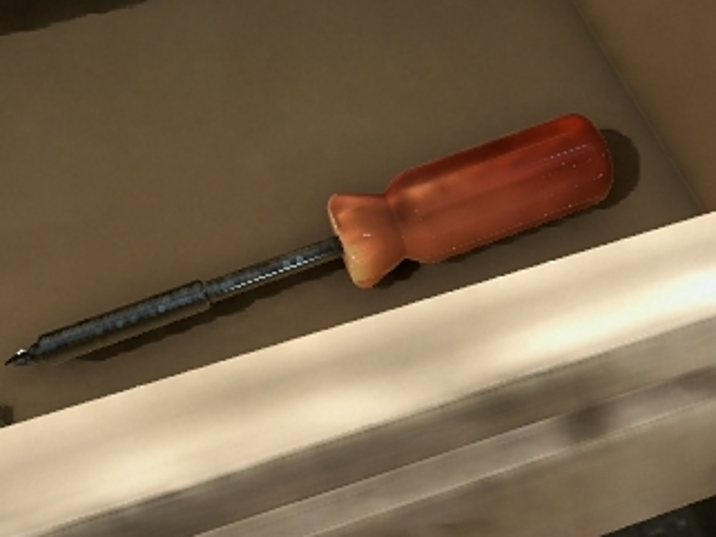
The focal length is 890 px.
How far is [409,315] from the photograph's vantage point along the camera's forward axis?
149 mm

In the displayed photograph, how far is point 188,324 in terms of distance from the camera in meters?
0.283

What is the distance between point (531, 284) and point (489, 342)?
0.043ft

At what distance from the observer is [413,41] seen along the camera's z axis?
1.107 feet

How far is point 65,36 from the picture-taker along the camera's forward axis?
0.357 meters

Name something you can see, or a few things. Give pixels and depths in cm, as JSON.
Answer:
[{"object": "red screwdriver", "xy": [487, 192], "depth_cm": 26.4}]

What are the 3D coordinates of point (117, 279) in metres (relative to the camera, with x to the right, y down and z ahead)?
(-0.077, 0.003, 0.294)

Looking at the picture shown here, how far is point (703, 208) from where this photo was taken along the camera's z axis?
28.3 centimetres

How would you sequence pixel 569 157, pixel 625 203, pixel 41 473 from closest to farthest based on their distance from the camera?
pixel 41 473 < pixel 569 157 < pixel 625 203

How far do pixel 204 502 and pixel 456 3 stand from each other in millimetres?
254

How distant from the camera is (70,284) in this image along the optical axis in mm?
295

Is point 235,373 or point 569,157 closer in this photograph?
point 235,373

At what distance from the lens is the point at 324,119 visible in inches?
12.65

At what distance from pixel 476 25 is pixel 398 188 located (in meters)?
0.105

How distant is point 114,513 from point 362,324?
0.047m

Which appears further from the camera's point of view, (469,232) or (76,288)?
(76,288)

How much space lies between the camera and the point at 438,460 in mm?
178

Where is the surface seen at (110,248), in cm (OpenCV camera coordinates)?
(-8.1, -0.7, 30.1)
